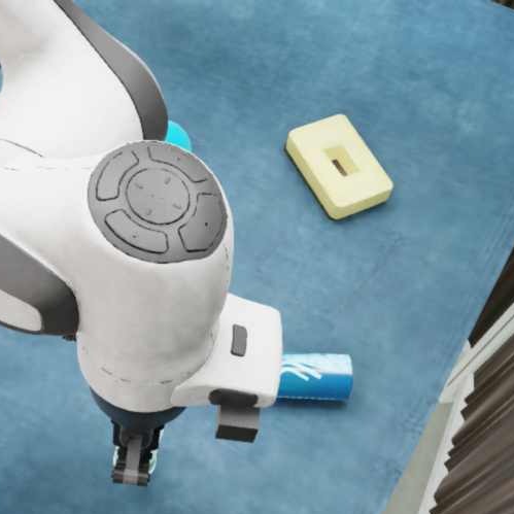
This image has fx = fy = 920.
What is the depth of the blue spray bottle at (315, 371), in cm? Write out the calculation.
Real size: about 4.1 cm
Endpoints: (314, 398), (316, 353)
Size in the image = sqrt((316 - 314)^2 + (398 - 353)^2) = 45 px
Distance = focal length * real size / size in the image = 920 * 4.1 / 45 = 83.8 cm
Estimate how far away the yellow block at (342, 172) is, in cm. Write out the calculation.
Real size: about 11.2 cm
Endpoints: (310, 123), (365, 208)
Size in the image = sqrt((365 - 310)^2 + (208 - 123)^2) = 101 px
Distance = focal length * real size / size in the image = 920 * 11.2 / 101 = 102.0 cm
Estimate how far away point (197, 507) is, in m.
0.811
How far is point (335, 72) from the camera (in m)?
1.060
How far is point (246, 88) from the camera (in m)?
1.048
